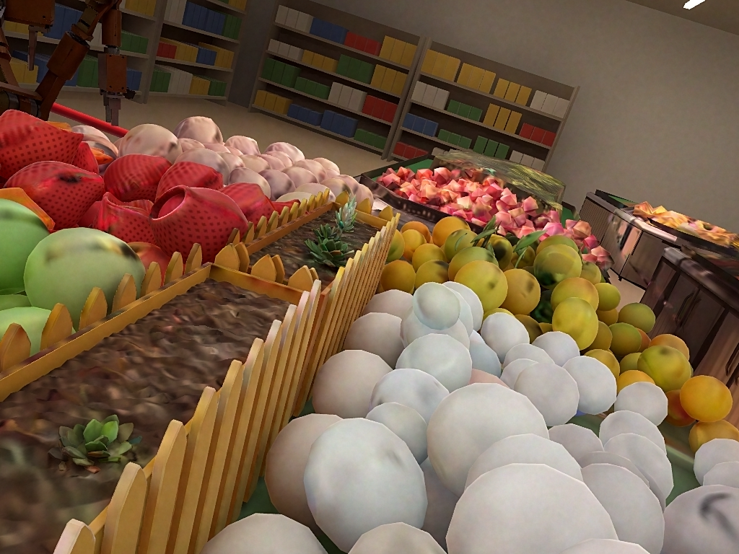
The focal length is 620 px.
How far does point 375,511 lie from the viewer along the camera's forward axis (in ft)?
1.169

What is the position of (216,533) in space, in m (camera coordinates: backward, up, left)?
(-0.414, -0.170, 0.102)

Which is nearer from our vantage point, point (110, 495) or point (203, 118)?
point (110, 495)

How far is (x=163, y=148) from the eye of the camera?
1.027 m

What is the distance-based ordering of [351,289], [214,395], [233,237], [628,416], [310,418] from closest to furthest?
[214,395], [310,418], [233,237], [351,289], [628,416]

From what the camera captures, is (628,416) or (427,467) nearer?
(427,467)

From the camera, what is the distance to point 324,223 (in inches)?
33.42

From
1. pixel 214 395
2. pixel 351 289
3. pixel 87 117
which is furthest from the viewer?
pixel 87 117

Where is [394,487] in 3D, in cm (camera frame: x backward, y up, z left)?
(-37.2, -12.5, -1.5)

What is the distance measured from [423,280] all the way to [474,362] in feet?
1.278

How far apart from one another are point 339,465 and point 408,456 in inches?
2.40

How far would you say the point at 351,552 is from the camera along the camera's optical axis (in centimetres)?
33.4

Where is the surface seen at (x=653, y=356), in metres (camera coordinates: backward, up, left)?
(-1.031, -0.132, -0.469)

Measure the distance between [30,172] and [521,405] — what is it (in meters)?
0.564

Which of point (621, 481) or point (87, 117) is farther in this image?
point (87, 117)

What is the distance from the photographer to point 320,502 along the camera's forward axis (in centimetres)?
35.8

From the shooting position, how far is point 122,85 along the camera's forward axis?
4.782 ft

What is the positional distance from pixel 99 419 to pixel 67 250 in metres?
0.146

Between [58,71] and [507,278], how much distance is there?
1.154m

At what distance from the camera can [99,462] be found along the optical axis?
0.293 m

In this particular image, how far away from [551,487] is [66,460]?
0.237m

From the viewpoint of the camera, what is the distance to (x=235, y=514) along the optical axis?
1.507 feet

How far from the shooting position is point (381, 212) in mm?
934
